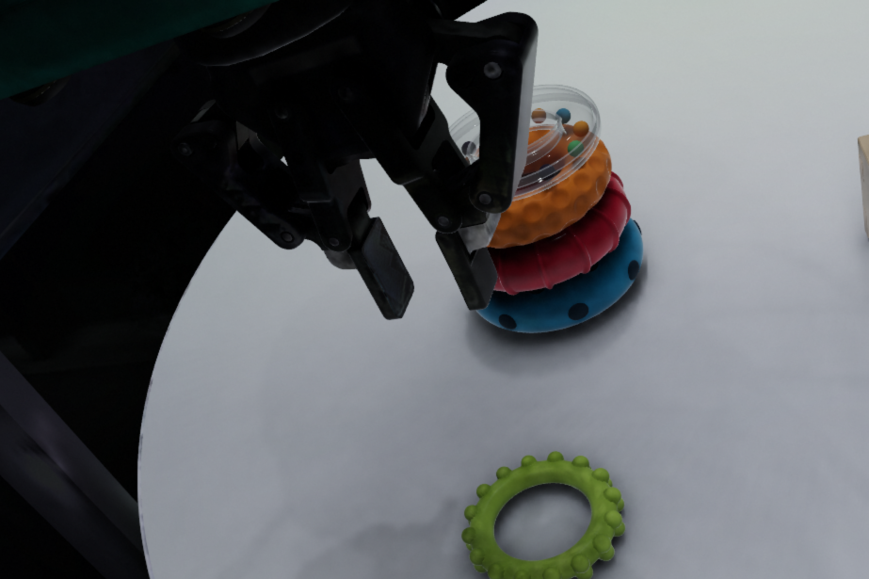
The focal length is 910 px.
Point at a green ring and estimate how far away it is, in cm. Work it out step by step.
Position in the image: (587, 479)
Endpoints: (469, 557), (619, 489)
Span in pixels = sqrt((619 - 469)^2 + (557 - 489)^2) = 165 px
Actual span: about 6.6 cm
Depth = focal length * actual span / span in pixels = 910 * 6.6 / 165 = 36.4 cm
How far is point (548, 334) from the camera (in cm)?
47.2
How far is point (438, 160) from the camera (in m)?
0.329
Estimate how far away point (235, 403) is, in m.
0.536
